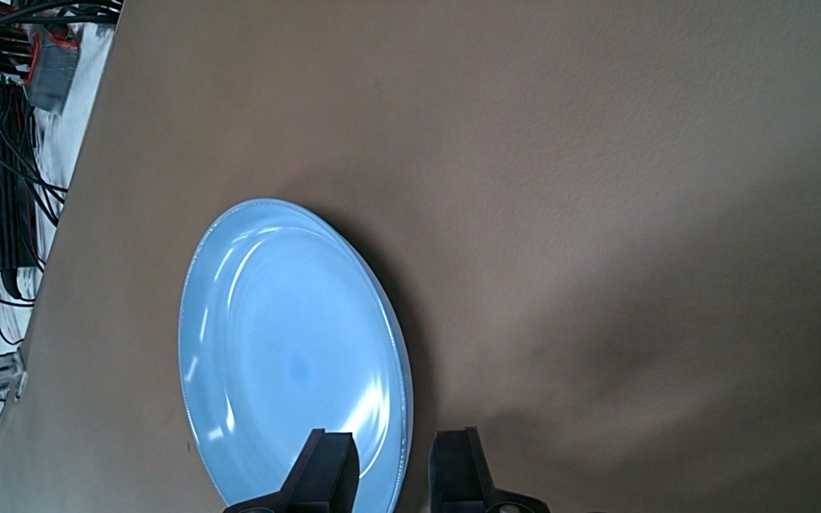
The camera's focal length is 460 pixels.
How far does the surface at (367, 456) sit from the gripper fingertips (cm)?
8.4 cm in a straight line.
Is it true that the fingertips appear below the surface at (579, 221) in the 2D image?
Yes.
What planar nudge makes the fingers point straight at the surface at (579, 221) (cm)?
The offset is 6.8 cm right and 8.4 cm up.
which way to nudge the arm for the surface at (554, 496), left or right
Right!
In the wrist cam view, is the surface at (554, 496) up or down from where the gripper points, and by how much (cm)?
Estimate: 2.5 cm down.
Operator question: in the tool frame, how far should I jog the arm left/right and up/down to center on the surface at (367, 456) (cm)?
The alignment correction needed for the surface at (367, 456) in the gripper's frame is 1.9 cm left and 3.6 cm down.
